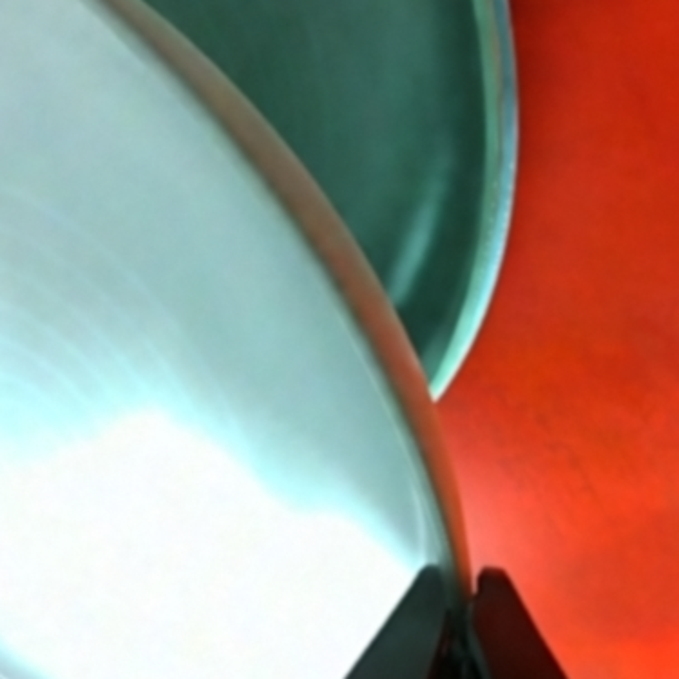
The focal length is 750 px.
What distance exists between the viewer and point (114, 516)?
141 millimetres

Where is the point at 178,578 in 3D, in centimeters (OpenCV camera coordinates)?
(-2.7, 4.3, 13.9)

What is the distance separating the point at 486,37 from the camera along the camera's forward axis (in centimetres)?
10.5

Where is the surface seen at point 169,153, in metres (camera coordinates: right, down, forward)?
(-0.021, -0.023, 0.102)

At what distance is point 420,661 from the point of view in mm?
68

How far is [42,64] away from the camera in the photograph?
0.349ft

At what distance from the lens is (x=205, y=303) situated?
0.109 meters

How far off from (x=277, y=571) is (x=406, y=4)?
9.8 centimetres

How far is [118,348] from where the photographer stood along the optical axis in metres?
0.122

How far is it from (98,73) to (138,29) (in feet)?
0.108

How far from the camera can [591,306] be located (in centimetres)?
14.4

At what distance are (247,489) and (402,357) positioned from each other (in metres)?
0.050

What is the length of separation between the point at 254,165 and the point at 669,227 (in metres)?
0.090

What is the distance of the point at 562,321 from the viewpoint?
14.9cm

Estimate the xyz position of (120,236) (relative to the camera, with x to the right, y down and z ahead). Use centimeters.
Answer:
(-2.9, -1.4, 11.2)

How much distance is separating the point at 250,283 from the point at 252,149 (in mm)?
33

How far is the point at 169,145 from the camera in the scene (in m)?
0.101
